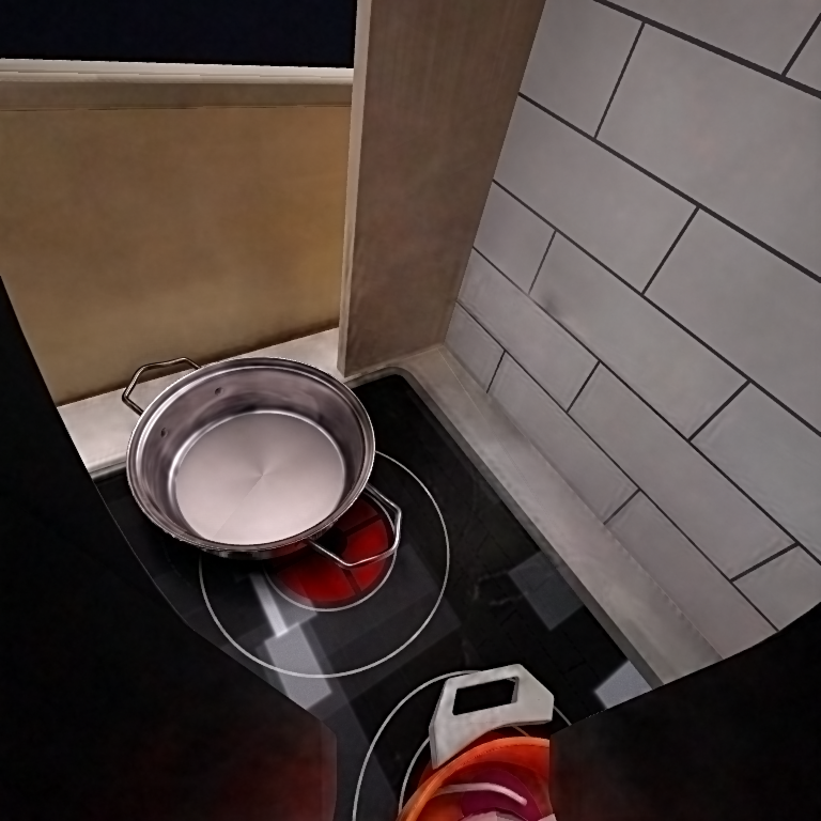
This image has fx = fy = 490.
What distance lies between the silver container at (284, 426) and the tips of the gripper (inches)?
The fingertips are 7.1 inches from the silver container.
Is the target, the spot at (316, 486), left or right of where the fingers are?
Left for the spot at (316, 486).
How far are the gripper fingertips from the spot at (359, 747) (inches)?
Roughly 3.9 inches.
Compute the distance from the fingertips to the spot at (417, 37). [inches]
I estimate 8.0 inches.
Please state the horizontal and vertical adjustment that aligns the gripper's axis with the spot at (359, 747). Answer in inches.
Move the gripper 0.9 inches left and 2.3 inches down.
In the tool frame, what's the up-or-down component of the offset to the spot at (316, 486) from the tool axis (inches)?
Offset is 0.7 inches up.
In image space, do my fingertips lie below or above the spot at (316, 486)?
The fingertips appear below the spot at (316, 486) in the camera image.
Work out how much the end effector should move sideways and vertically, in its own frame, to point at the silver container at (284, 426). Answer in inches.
Go 2.7 inches left and 1.8 inches up.
